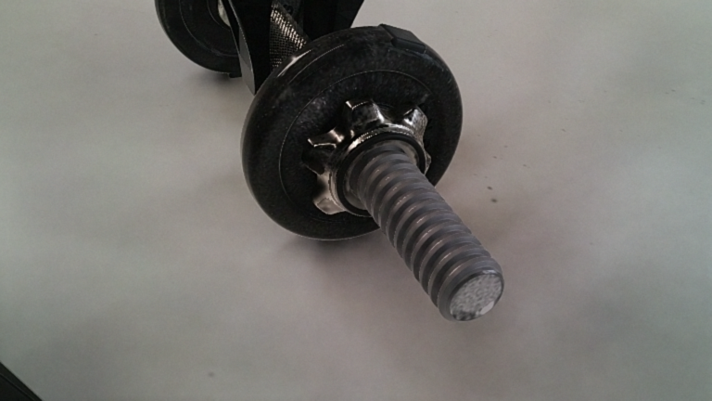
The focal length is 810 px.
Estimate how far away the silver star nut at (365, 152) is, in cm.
31.6
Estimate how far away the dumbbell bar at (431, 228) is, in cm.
27.8
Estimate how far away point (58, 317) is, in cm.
30.5
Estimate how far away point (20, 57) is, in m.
0.463
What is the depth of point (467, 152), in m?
0.414
